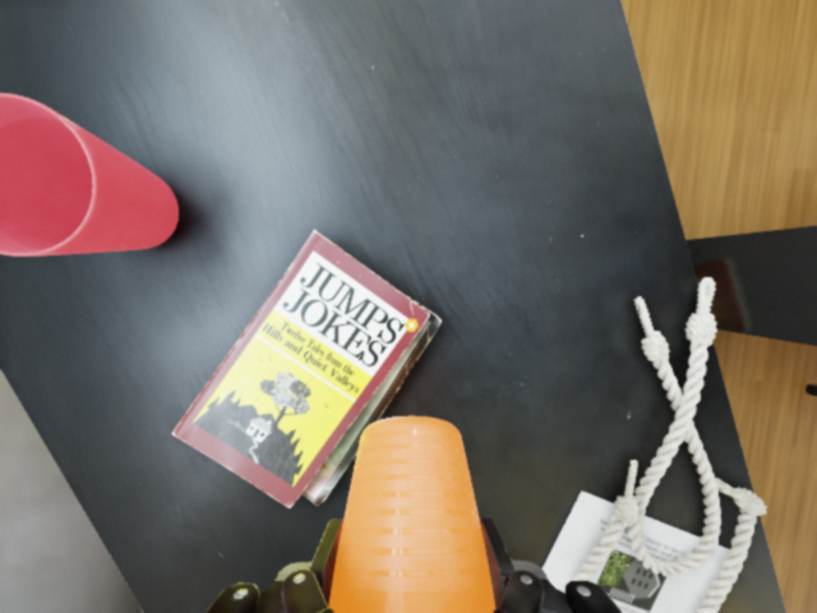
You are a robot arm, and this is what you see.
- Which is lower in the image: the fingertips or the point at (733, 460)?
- the fingertips
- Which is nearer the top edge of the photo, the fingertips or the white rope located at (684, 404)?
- the white rope located at (684, 404)
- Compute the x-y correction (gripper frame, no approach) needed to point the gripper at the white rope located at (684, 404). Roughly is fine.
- 23 cm right, 4 cm up
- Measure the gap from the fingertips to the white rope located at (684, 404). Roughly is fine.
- roughly 25 cm
